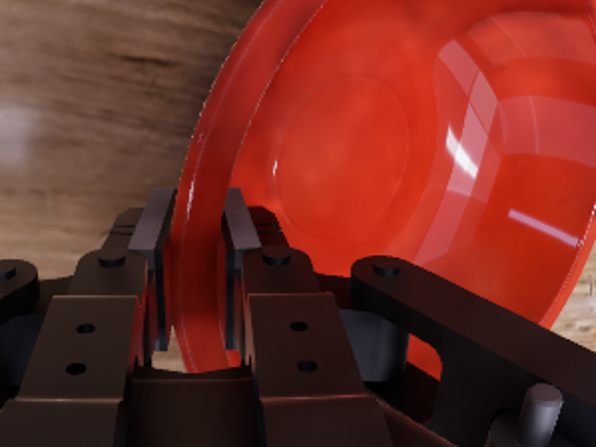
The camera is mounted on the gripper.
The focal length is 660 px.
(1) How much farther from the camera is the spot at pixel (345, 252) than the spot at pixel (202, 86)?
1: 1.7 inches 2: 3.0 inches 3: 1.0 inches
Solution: 1
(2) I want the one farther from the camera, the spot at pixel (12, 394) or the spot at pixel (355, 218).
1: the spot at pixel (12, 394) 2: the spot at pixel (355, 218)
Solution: 2
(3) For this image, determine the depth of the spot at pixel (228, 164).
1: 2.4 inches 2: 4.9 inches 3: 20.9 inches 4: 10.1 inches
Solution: 2
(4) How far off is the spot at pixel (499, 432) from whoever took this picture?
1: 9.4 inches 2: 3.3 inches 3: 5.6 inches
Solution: 2
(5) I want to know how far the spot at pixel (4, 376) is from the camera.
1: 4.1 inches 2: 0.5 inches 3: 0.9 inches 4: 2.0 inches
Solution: 1
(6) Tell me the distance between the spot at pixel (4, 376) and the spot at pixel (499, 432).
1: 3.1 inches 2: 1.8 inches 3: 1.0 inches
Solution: 1
